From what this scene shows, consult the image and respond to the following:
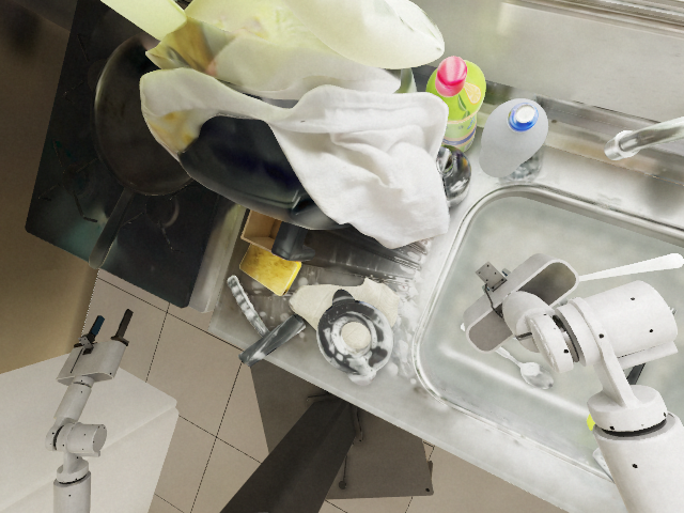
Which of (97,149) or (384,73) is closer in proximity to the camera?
(384,73)

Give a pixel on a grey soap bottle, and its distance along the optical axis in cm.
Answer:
(502,154), 43.5 cm

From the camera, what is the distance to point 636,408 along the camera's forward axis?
338 millimetres

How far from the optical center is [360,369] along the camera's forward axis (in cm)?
66.4

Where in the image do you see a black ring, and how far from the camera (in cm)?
(340,352), 67.1 cm

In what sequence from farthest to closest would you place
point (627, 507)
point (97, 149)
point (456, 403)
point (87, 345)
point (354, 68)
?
point (87, 345), point (97, 149), point (456, 403), point (627, 507), point (354, 68)

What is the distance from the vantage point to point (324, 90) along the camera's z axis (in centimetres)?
32.6

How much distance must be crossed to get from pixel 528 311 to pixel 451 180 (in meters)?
0.173

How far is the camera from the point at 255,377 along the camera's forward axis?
4.703ft

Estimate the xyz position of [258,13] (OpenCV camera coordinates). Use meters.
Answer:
(-0.071, -0.206, 0.329)

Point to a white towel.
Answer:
(348, 110)

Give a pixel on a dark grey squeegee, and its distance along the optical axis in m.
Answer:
(275, 340), 0.710 m

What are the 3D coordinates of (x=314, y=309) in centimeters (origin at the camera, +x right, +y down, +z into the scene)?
(-4.8, 9.2, 68.0)

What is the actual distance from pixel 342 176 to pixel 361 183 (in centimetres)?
2.0

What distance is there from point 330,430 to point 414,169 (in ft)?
3.144

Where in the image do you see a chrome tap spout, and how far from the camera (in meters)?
(643, 138), 0.292 meters

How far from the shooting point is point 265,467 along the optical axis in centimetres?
96.6

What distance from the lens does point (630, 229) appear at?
59.0 cm

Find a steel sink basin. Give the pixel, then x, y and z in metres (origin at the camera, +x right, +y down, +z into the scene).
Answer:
(500, 416), at (0.258, 0.260, 0.633)

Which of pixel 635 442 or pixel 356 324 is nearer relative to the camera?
pixel 635 442

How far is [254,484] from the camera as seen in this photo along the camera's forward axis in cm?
89.7

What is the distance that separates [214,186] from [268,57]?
162 mm

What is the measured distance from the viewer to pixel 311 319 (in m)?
0.691
